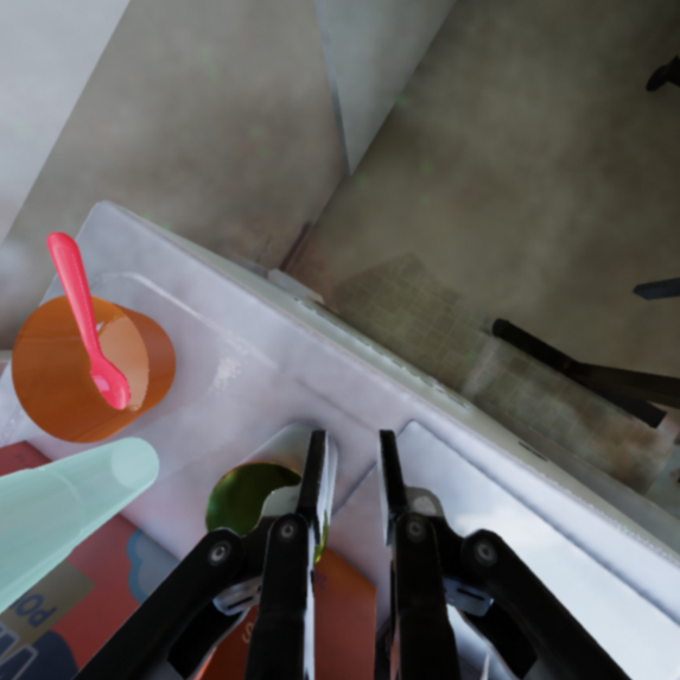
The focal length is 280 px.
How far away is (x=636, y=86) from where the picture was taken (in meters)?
1.001

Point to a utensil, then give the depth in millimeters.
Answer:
(101,374), 261 millimeters

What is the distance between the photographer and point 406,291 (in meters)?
1.131

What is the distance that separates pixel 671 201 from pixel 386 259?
110.4 centimetres

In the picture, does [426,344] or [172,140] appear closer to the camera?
[172,140]

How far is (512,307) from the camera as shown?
42.56 inches

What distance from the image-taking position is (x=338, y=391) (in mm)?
250

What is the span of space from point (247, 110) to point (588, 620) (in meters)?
0.868

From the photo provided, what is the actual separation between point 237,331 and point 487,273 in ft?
3.650

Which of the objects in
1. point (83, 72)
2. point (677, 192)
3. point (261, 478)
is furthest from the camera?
point (677, 192)

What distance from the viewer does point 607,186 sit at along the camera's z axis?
102.4cm

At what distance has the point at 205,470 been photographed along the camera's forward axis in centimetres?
27.1

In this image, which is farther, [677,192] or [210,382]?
[677,192]

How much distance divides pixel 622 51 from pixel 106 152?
5.772 ft

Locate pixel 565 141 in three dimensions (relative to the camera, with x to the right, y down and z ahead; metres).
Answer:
(0.891, -0.779, 1.039)

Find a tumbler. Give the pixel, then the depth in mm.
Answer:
[64,499], 190 mm

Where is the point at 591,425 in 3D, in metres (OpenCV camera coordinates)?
(1.004, 0.341, 1.056)

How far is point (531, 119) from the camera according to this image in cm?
105.2

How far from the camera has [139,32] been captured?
357 millimetres
